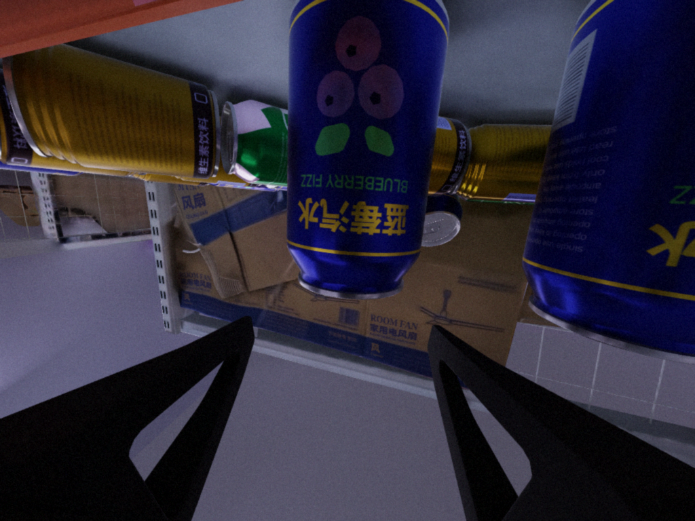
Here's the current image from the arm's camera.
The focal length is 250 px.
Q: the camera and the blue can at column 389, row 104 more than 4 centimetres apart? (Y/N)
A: Y.
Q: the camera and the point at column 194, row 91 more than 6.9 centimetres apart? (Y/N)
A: Y.
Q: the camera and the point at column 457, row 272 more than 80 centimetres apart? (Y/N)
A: N.
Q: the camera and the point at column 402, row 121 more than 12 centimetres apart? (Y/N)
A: N.
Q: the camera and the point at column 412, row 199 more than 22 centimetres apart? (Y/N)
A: N.
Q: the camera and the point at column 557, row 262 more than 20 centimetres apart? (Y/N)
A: N.
